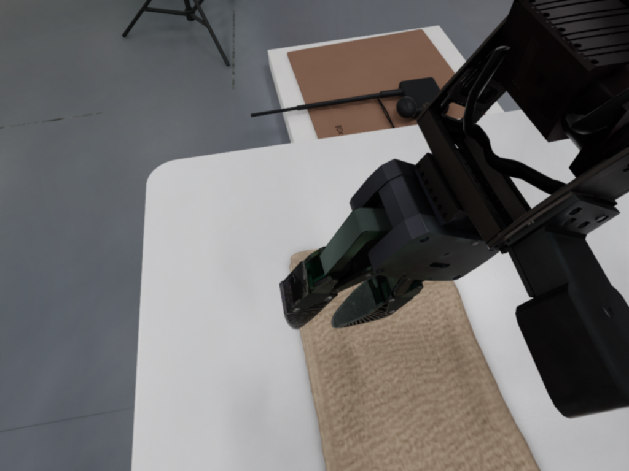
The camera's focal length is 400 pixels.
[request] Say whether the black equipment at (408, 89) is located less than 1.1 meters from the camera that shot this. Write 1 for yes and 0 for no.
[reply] 0
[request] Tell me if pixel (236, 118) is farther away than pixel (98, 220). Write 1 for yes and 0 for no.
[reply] 1
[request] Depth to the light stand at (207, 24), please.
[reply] 1.91 meters
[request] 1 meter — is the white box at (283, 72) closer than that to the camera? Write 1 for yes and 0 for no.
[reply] 0
